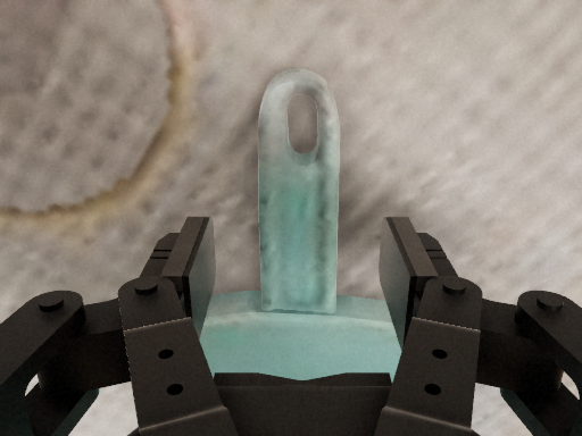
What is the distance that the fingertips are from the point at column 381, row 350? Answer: about 6 centimetres
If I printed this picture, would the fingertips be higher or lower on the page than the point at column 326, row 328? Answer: higher
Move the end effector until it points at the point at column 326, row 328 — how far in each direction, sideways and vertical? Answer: 1 centimetre right, 4 centimetres down
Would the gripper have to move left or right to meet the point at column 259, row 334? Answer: left
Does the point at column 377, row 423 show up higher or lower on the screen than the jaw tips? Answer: lower
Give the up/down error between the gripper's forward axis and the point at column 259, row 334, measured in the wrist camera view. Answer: 4 centimetres down
